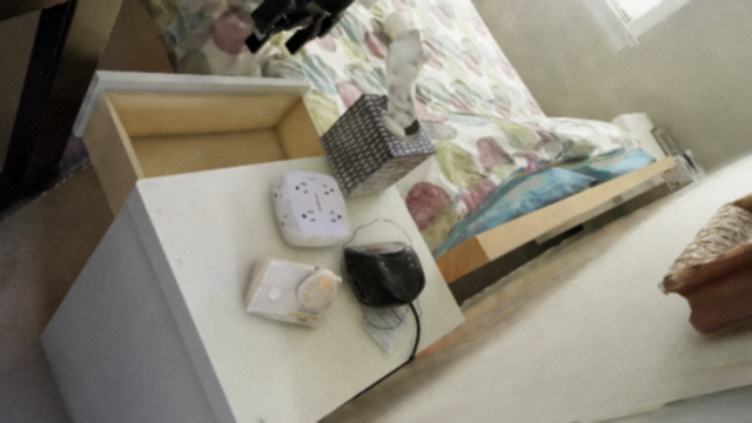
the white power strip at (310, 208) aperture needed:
10.8 centimeters
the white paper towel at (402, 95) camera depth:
76.4 centimeters
